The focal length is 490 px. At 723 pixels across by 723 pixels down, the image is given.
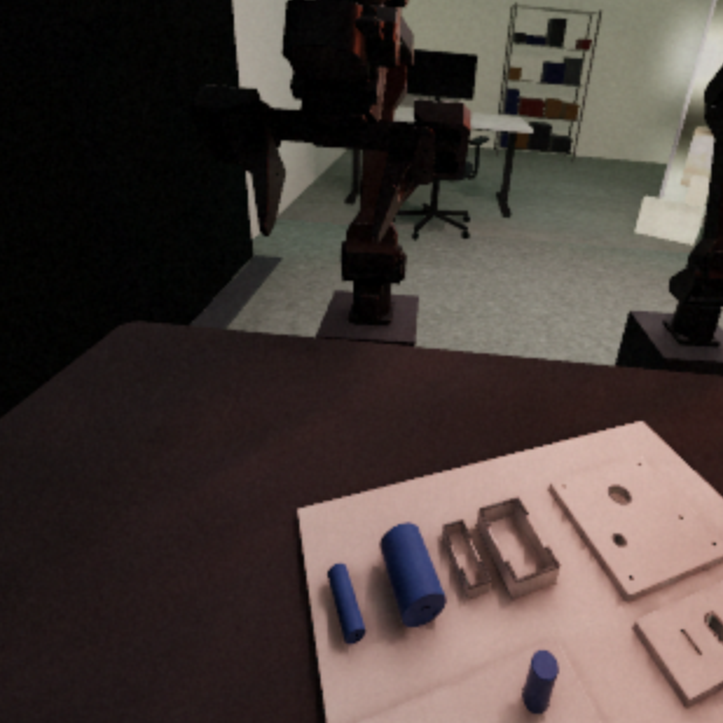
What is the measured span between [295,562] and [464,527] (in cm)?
13.6

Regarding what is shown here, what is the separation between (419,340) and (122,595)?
1.893m

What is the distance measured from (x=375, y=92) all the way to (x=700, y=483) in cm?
47.7

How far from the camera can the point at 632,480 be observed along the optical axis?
0.461m

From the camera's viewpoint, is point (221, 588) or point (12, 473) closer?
point (221, 588)

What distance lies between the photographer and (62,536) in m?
0.479

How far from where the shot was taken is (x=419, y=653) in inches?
14.86

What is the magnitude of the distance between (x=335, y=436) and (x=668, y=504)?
0.328 meters

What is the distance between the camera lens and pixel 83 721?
14.89 inches

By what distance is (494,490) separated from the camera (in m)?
0.475

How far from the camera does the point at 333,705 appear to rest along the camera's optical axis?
362 millimetres

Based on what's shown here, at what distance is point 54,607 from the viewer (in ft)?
1.426

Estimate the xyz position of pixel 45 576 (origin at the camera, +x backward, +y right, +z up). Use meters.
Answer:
(-0.453, -0.214, -0.137)

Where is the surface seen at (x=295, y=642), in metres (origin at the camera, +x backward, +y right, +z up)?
(-0.399, -0.029, -0.175)

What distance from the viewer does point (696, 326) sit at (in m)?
0.644

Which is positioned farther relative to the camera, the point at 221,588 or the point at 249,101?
the point at 221,588

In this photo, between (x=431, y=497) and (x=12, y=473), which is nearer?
(x=431, y=497)
